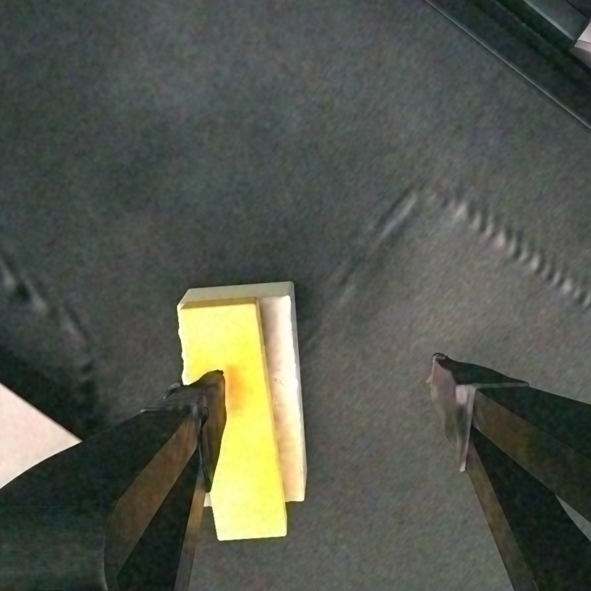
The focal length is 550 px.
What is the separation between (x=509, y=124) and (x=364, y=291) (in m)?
0.069

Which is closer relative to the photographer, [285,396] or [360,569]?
[285,396]

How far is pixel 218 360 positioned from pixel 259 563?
0.327 feet

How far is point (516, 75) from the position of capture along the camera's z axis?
172 millimetres

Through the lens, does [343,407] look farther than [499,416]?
Yes

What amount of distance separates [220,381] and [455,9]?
13.1 cm

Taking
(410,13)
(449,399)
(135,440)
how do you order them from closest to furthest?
(135,440) → (449,399) → (410,13)

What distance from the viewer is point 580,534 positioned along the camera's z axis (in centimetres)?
10.5

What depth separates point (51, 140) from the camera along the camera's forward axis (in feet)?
0.577

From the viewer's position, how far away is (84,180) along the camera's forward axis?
0.586 ft

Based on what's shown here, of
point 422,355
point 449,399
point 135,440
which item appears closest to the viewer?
point 135,440

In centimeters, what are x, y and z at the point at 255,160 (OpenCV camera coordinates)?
(-1.3, -4.3, 17.7)

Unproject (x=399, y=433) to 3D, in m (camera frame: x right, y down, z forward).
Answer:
(0.037, 0.050, 0.197)

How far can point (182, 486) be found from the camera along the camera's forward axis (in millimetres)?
118

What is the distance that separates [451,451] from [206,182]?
0.128 meters

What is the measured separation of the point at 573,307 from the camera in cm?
18.7

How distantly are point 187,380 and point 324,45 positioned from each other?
0.366 feet

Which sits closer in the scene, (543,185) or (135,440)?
(135,440)

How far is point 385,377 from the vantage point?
19.3 centimetres

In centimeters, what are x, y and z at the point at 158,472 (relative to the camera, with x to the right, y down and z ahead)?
(-2.3, 3.0, 9.3)

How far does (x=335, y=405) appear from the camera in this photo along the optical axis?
0.195 metres

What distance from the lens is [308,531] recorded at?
8.09 inches

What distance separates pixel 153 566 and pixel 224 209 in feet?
0.363
